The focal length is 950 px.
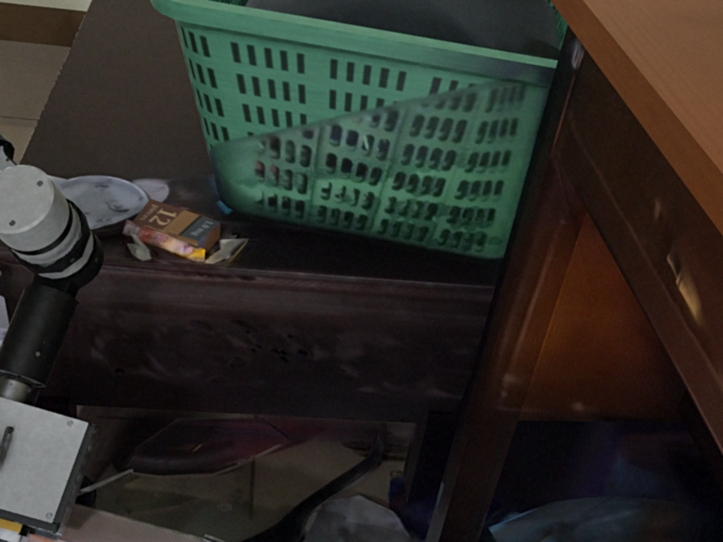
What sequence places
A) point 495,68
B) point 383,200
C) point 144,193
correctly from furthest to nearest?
point 144,193, point 383,200, point 495,68

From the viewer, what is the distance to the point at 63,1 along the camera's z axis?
2217mm

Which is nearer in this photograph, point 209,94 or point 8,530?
point 8,530

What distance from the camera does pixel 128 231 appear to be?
0.984 m

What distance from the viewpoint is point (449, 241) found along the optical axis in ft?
3.349

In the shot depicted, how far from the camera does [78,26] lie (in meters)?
2.245

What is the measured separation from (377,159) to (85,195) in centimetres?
33.6

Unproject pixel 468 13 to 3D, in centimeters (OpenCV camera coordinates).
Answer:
(11.9, -28.7, 106.2)

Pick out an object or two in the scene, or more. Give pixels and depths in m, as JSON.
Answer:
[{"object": "cigarette pack", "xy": [189, 233], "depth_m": 0.979}, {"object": "small white wrapper", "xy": [224, 253], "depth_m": 0.979}]

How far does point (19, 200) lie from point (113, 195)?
0.374m

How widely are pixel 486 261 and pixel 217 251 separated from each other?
0.963ft

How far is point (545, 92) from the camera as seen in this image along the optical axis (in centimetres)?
86.8

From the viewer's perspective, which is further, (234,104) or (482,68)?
(234,104)

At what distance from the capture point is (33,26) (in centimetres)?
223.9

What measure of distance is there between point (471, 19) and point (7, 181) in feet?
1.854

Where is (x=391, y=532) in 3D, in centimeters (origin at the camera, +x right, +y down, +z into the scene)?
(3.9, 33.9, 123.4)

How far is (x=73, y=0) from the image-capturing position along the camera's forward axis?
2.217 metres

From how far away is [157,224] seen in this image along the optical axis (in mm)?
990
